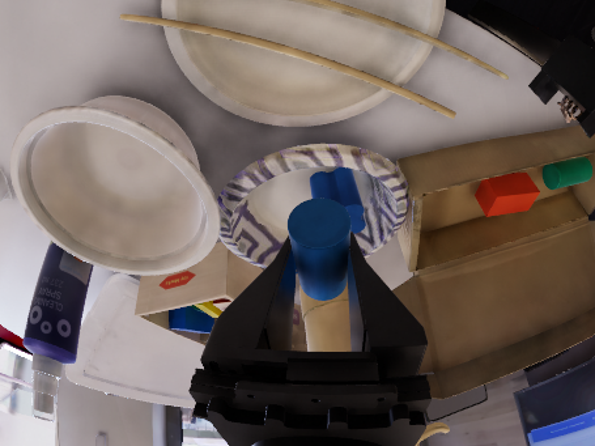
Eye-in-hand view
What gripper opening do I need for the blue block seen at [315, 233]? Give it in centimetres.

2.7 centimetres

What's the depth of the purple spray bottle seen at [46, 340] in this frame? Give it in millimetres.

136 millimetres

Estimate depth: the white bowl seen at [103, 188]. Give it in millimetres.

202 millimetres

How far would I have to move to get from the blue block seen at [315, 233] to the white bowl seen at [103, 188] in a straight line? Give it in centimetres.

19.7 centimetres

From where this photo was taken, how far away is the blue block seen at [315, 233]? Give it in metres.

0.134 metres

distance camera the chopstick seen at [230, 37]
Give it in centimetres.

13.0 centimetres

